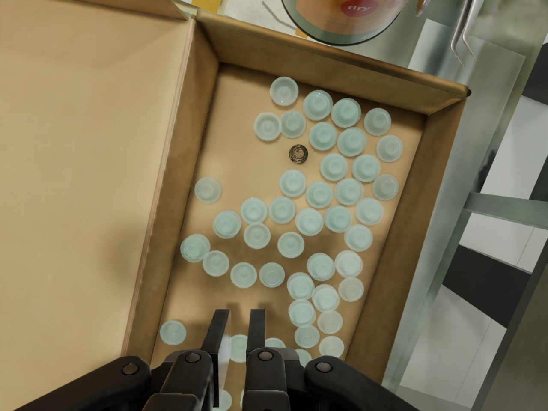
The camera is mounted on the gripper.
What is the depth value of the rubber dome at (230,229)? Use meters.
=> 0.161
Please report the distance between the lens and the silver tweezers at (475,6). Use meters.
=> 0.151
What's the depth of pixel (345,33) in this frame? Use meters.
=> 0.149
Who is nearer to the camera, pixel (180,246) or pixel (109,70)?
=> pixel (109,70)
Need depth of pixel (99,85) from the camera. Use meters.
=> 0.125
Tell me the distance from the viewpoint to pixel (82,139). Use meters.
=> 0.127
